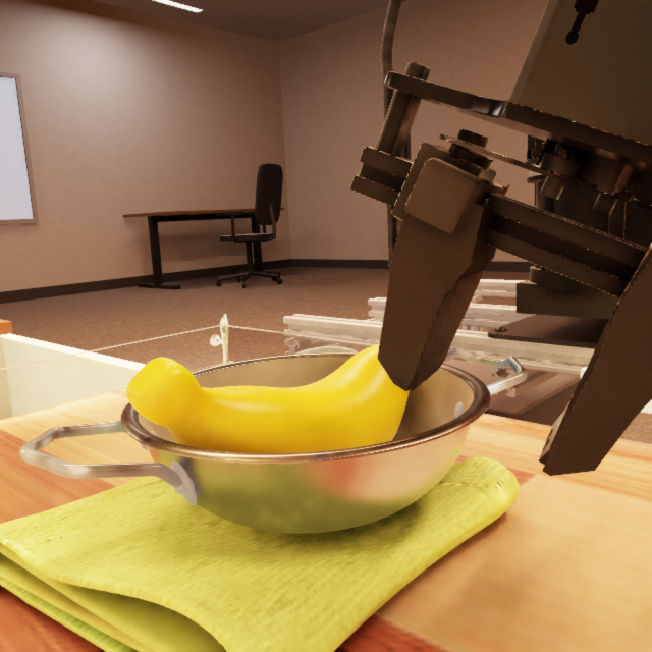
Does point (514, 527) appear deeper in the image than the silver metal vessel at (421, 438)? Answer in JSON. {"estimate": true}
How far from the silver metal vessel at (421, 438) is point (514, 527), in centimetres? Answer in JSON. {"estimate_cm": 5.6}
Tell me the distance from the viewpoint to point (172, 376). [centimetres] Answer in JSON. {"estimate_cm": 13.2}
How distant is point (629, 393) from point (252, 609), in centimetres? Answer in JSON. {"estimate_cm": 8.2}
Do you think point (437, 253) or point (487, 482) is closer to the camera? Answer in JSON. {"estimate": "point (437, 253)"}
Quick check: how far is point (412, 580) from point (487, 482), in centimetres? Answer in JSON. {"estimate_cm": 3.8}
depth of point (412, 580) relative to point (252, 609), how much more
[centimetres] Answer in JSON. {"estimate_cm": 2.7}
